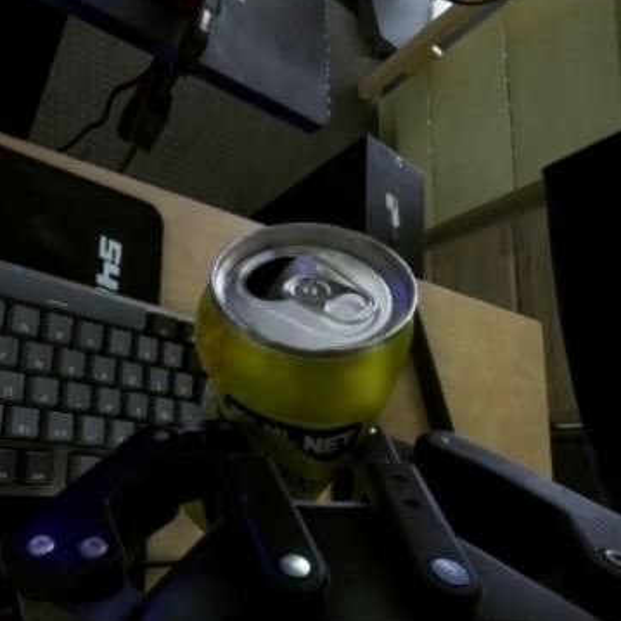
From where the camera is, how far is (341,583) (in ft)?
0.238

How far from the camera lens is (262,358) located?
108 mm

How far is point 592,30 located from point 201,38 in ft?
5.425

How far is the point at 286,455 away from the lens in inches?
4.70

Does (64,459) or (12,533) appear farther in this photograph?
(64,459)

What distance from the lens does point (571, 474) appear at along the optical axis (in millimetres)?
1630

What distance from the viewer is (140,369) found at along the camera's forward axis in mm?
252

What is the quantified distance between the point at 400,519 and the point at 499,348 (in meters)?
0.662

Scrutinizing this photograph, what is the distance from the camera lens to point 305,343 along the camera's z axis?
112mm

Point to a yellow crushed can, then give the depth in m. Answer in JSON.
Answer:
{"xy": [322, 315], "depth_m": 0.118}

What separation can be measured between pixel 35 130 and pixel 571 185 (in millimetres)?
1093

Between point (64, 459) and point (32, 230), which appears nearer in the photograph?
point (64, 459)

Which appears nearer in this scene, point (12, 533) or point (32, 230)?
point (12, 533)

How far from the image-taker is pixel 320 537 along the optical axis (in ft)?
0.274

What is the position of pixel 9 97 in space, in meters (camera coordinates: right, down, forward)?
(-0.373, -0.252, 0.516)

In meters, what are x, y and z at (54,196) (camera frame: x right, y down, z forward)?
(-0.171, -0.073, 0.272)

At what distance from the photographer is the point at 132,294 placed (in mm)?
295

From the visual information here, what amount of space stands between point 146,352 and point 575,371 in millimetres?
419
